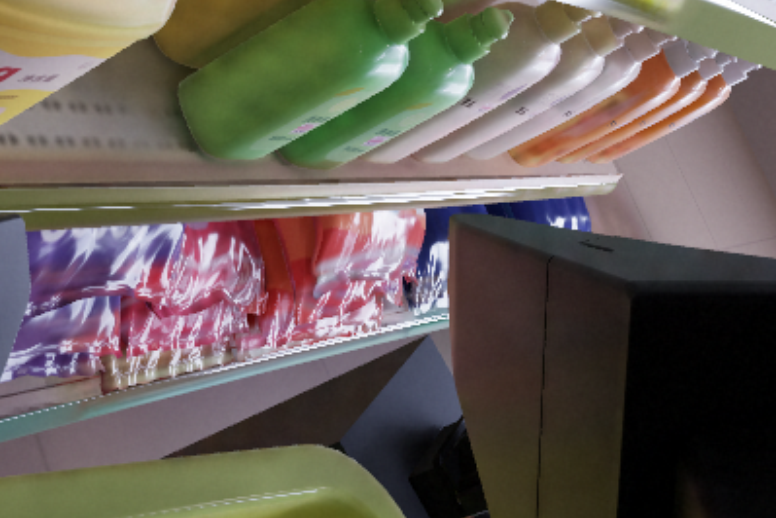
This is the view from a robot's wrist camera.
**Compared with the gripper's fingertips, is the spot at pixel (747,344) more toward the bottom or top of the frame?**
Bottom.

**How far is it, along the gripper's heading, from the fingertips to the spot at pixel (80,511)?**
0.199 m.

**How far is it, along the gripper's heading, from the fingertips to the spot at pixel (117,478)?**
0.219 m.

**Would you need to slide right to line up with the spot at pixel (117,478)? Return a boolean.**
False

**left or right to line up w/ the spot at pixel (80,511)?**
Left.

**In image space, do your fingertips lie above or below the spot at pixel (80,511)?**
Above.

